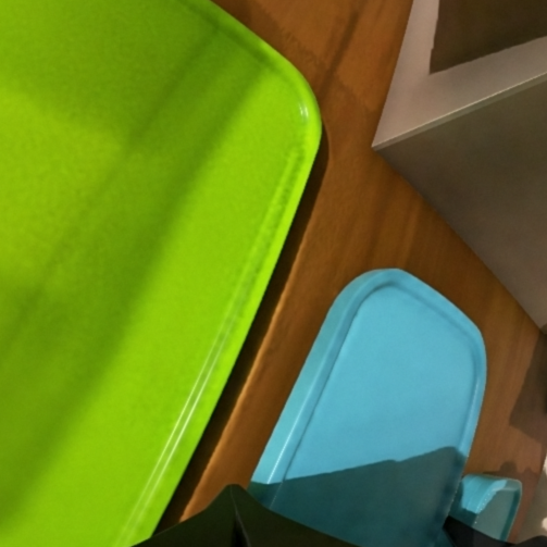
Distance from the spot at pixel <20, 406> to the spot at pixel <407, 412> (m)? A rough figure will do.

about 0.14 m

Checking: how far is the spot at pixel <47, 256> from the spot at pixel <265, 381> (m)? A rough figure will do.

about 0.09 m

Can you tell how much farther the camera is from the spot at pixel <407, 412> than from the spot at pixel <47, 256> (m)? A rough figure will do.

about 0.06 m

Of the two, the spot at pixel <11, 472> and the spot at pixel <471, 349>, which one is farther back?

the spot at pixel <471, 349>

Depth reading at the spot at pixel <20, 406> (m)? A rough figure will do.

about 0.10 m

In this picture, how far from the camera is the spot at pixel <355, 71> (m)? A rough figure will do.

about 0.19 m

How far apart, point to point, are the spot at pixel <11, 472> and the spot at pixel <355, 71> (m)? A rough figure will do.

about 0.21 m

